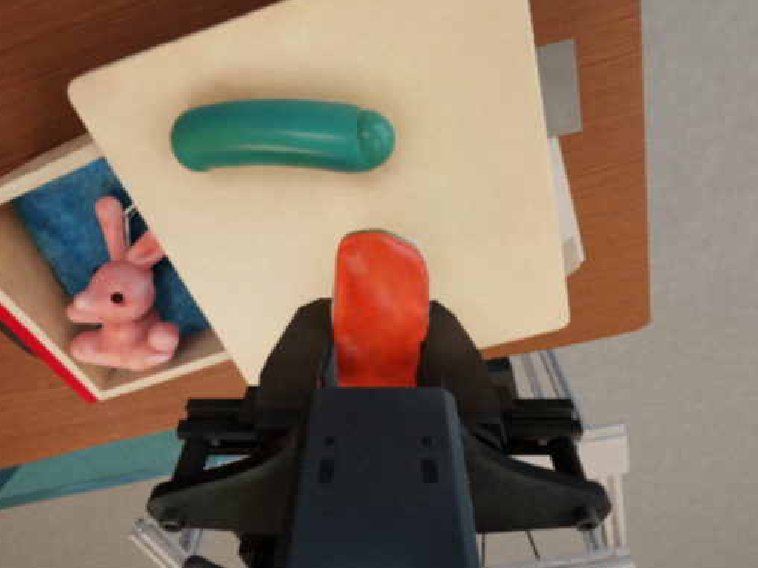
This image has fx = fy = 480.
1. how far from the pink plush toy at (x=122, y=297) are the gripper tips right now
Around 13.2 centimetres, I'd say.
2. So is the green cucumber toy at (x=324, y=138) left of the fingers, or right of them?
Left, no doubt.
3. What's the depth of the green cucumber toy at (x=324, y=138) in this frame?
Looks like 14.3 centimetres.
